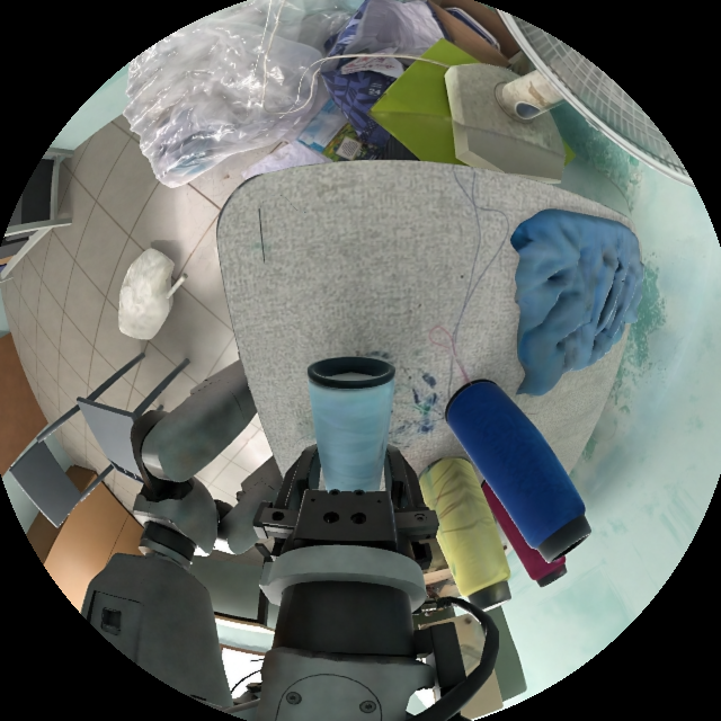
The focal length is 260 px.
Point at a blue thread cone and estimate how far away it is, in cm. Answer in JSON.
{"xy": [531, 490], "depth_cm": 12.5}
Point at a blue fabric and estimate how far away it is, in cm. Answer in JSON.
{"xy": [555, 277], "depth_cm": 18.0}
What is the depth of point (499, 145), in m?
0.25
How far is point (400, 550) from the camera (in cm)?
7.7
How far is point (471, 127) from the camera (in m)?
0.23
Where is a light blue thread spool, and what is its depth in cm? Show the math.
Location: (354, 461)
Edge pixels: (314, 424), (389, 424)
Size in pixels = 389 - 314 = 75 px
Real size: about 4.3 cm
Distance from the camera = focal length * real size / size in pixels = 260 * 4.3 / 75 = 14.9 cm
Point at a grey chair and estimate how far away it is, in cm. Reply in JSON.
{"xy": [119, 425], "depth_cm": 53.6}
